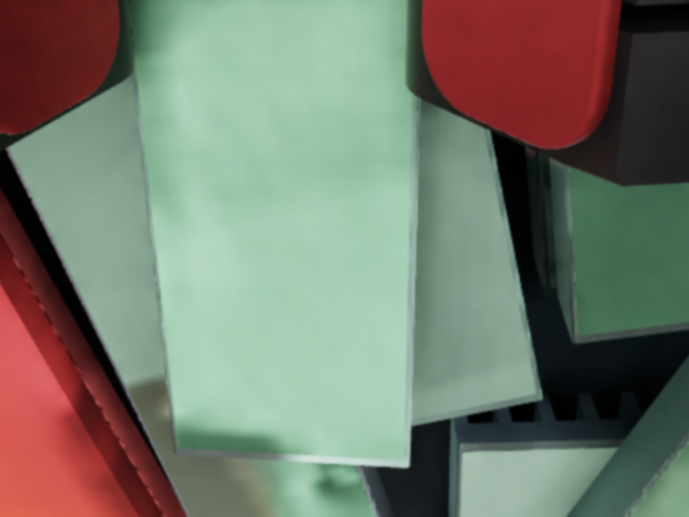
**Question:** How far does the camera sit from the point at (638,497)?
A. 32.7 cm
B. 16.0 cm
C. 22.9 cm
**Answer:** C

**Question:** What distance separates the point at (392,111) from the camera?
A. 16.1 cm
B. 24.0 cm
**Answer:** A

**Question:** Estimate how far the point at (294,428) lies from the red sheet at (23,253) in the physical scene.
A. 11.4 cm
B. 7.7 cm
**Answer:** B

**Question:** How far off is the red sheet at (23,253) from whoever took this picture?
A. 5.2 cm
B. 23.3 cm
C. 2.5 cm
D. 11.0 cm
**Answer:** B

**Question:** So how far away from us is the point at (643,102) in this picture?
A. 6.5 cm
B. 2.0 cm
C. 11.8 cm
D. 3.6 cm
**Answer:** C

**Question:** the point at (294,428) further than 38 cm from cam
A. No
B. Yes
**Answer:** A

